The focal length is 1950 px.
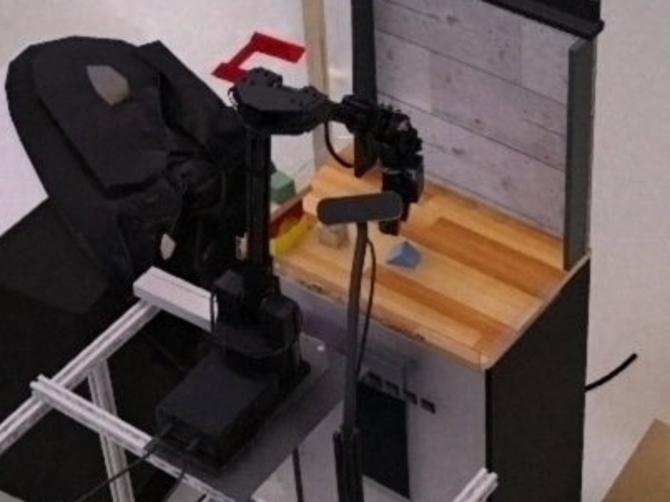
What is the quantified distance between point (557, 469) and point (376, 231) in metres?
0.446

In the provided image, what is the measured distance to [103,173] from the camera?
2.650 meters

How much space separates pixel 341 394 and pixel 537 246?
364mm

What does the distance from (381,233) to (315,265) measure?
10.3 cm

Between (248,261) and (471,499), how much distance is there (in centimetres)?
37.3

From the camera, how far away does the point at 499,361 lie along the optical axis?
7.878ft

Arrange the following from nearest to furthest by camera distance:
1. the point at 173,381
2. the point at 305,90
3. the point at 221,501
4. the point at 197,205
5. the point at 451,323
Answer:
1. the point at 305,90
2. the point at 221,501
3. the point at 451,323
4. the point at 197,205
5. the point at 173,381

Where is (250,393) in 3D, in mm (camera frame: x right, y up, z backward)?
(-98, -164, -2252)

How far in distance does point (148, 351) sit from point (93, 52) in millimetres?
484

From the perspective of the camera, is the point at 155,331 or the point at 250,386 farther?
the point at 155,331

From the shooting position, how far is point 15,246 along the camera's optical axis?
2.655 metres

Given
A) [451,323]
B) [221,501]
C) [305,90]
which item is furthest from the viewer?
[451,323]

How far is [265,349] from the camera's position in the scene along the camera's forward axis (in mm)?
2253

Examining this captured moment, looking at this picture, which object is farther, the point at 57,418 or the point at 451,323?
the point at 57,418

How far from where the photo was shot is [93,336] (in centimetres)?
259.2

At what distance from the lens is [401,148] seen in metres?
2.367

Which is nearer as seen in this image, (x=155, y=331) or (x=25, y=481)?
(x=155, y=331)

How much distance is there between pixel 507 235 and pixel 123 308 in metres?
0.526

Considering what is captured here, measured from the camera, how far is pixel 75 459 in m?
2.796

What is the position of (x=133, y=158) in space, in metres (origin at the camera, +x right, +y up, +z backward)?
(-0.277, 0.127, -2.675)

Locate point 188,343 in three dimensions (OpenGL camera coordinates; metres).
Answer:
(-0.210, -0.132, -2.798)

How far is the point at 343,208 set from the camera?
2033 mm

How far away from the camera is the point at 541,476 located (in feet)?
8.770
